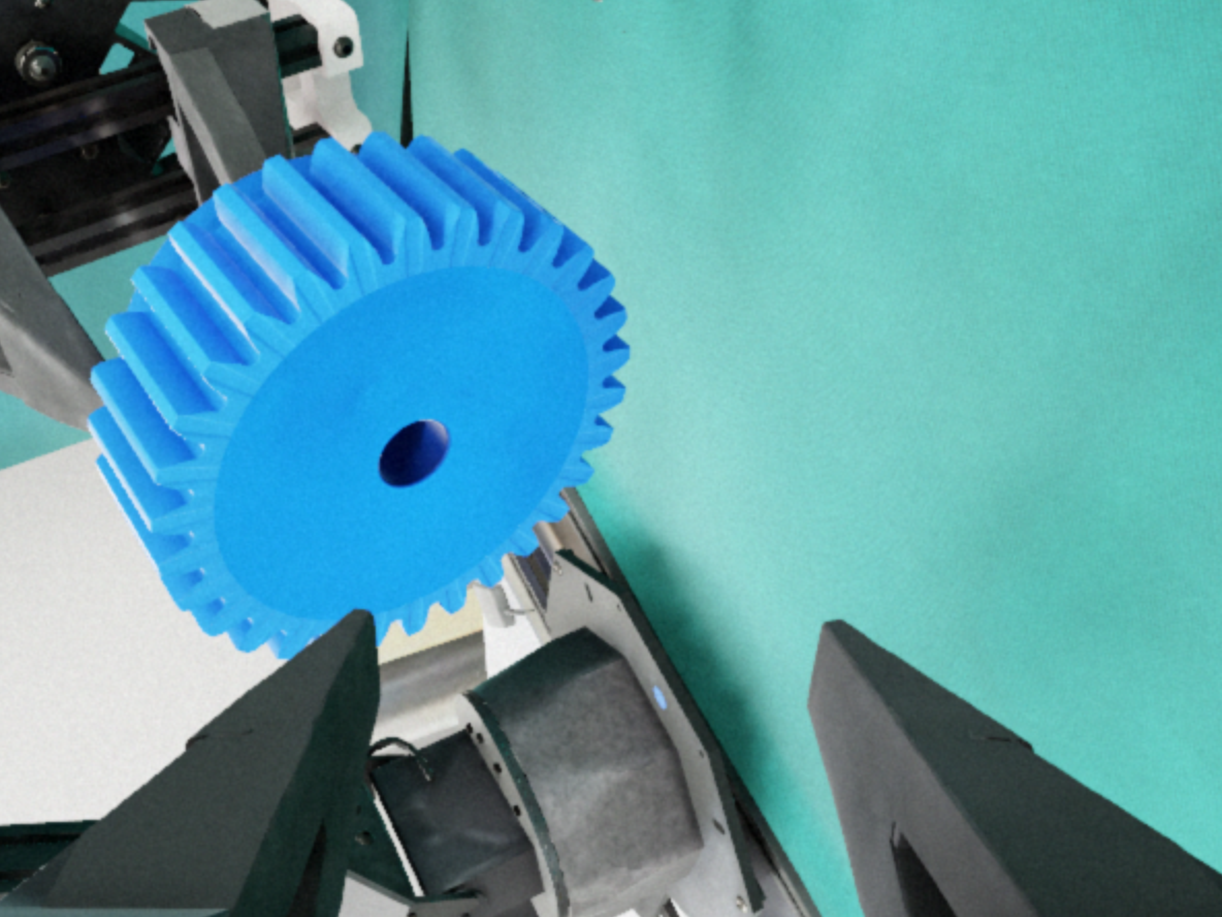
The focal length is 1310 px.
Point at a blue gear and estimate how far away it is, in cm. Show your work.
Location: (331, 451)
Edges: (148, 561), (555, 219)
Span in pixels = √((555 − 148)² + (561 − 219)²) = 532 px
Real span ≈ 8.9 cm
Distance = focal length × real span ÷ span in pixels = 1310 × 8.9 ÷ 532 = 21.9 cm
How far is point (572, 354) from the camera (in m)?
0.245
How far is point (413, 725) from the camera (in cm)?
164.1
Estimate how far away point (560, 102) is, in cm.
58.4
